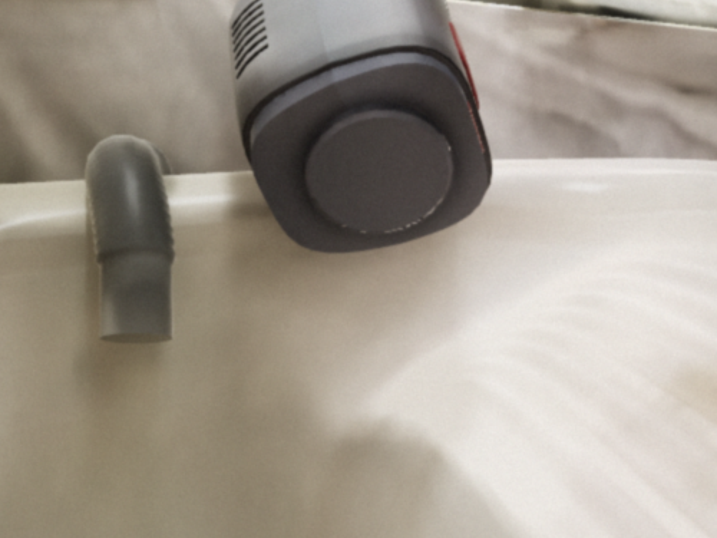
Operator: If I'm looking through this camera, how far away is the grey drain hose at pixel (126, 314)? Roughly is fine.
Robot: about 37cm
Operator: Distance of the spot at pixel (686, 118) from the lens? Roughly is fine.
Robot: about 57cm
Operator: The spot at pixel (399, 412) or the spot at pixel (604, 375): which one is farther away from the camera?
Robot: the spot at pixel (399, 412)
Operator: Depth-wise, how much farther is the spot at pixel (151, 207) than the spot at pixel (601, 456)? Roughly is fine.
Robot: about 6cm
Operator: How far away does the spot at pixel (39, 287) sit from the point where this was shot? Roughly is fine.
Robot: about 41cm
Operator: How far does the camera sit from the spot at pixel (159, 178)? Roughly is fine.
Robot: about 41cm
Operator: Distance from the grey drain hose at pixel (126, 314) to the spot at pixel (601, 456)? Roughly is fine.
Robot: about 19cm
